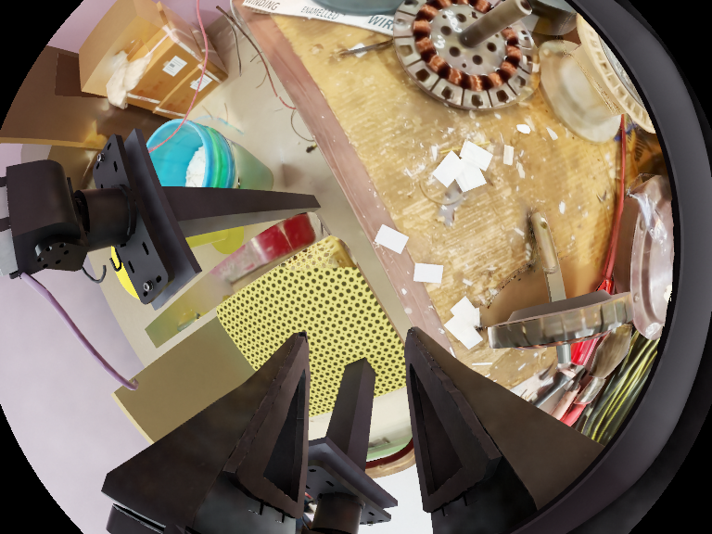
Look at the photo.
By my estimate, the copper wound stator located at (480, 57) is 15.2 centimetres from the camera.
Depth comparison of pixel (429, 387) and pixel (69, 197): the farther is pixel (69, 197).
The depth of pixel (239, 491) is 3.3 centimetres.
